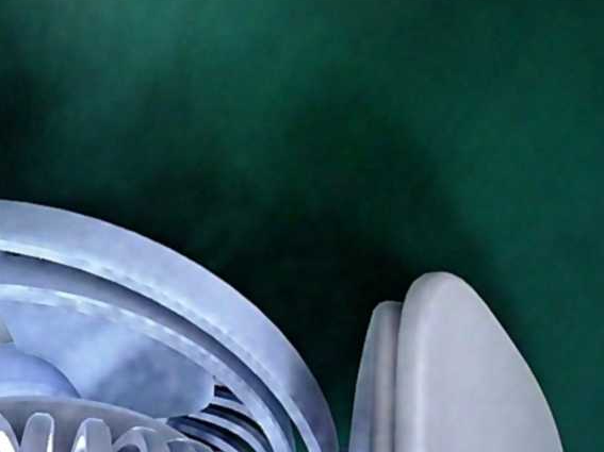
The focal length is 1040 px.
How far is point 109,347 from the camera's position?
0.25m

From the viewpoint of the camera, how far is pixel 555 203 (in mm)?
274

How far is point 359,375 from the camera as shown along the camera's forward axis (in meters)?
0.23

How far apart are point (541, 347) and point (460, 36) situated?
10.4 centimetres

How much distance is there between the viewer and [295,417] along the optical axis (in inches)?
9.14

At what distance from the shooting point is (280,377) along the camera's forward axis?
0.23 meters

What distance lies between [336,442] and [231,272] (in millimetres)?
56

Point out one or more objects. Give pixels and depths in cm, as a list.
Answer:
- white fan [59,322]: 25.1 cm

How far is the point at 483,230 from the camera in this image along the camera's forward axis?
0.912ft

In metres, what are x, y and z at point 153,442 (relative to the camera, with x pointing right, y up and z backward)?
(-0.023, -0.034, -0.162)

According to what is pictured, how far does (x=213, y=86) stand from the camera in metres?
0.25

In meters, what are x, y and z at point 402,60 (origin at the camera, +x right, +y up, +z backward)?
(0.023, 0.039, -0.246)

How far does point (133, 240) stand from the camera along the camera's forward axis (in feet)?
0.72
